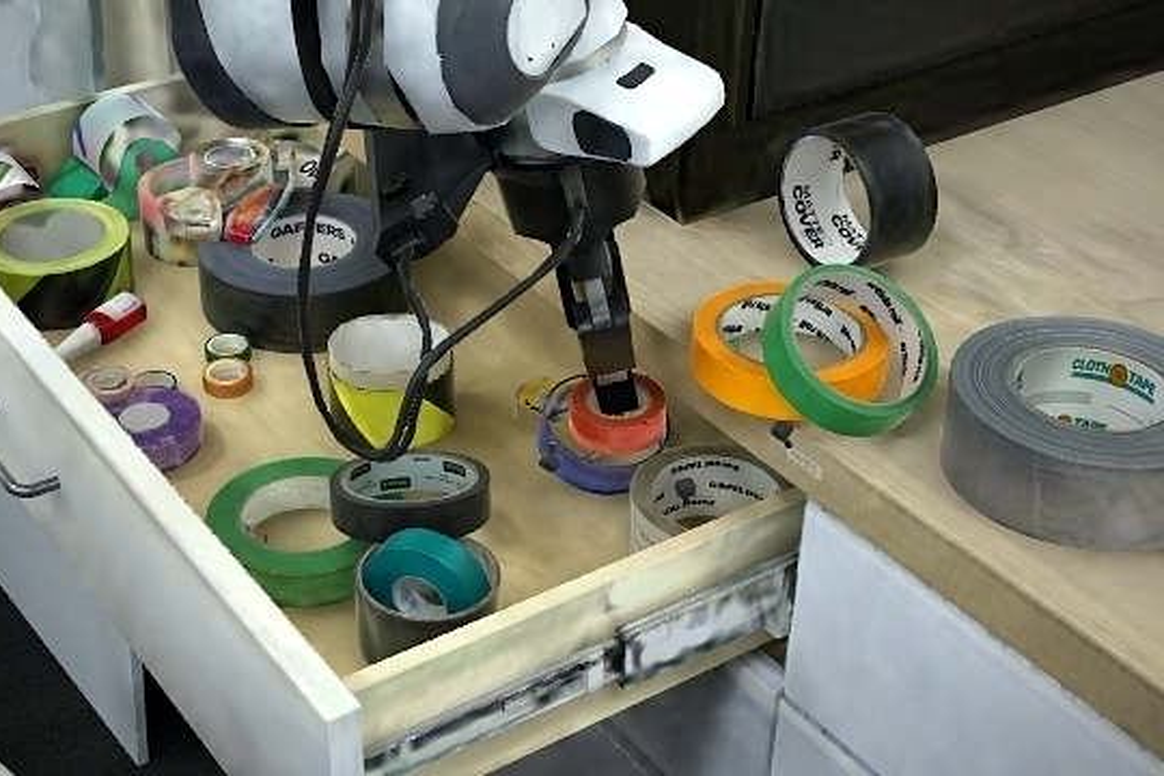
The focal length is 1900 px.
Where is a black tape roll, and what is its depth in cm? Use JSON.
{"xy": [904, 164], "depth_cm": 108.7}
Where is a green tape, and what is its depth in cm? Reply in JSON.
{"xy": [897, 328], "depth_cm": 101.6}
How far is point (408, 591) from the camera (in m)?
1.078
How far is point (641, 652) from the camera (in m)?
1.033
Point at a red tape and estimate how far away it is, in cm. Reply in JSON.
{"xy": [583, 397], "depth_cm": 104.7}
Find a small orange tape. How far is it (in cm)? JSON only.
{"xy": [214, 367], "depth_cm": 130.8}
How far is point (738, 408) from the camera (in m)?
1.008
